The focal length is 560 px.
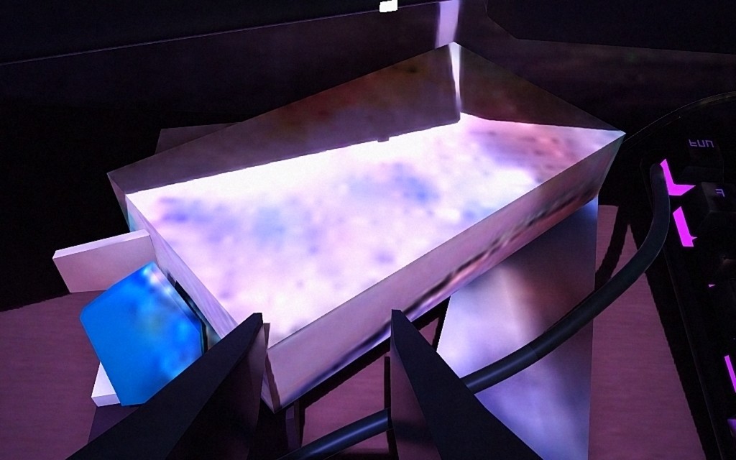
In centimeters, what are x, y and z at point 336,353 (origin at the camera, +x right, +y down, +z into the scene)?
(-0.8, 3.2, 14.6)

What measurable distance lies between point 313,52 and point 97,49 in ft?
0.594

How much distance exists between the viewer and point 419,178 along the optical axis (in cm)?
16.4

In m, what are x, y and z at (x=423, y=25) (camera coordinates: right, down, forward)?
(0.026, -0.095, 0.261)

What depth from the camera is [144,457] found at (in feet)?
0.241

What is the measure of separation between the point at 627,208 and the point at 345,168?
0.481 ft

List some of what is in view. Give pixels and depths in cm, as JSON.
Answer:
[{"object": "keyboard cable", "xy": [589, 305], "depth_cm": 15.3}, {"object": "box", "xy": [289, 186], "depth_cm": 15.9}, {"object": "thin cable", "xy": [687, 108], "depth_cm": 23.8}]

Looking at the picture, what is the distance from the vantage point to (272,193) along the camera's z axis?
156 millimetres

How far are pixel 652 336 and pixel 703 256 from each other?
3.4cm

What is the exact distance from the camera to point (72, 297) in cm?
20.7

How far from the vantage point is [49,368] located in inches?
7.36

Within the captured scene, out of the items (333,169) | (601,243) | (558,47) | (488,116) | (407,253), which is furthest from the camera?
(558,47)

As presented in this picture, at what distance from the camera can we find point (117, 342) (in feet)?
0.480

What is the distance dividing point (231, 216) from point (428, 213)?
0.053 metres

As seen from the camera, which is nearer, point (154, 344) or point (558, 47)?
point (154, 344)

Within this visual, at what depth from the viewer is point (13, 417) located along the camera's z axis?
0.175 metres

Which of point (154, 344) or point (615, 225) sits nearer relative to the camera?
point (154, 344)

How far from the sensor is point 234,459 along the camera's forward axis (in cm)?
10.0
